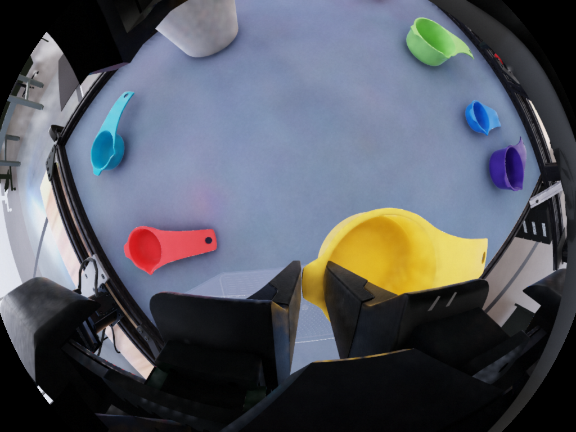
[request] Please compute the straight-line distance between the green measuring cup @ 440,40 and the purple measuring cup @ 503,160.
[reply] 0.221 m
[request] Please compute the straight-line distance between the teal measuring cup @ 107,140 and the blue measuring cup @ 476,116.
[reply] 0.621 m
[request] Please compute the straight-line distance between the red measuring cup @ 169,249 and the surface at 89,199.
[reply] 0.225 m
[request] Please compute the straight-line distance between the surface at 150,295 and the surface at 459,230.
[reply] 0.495 m
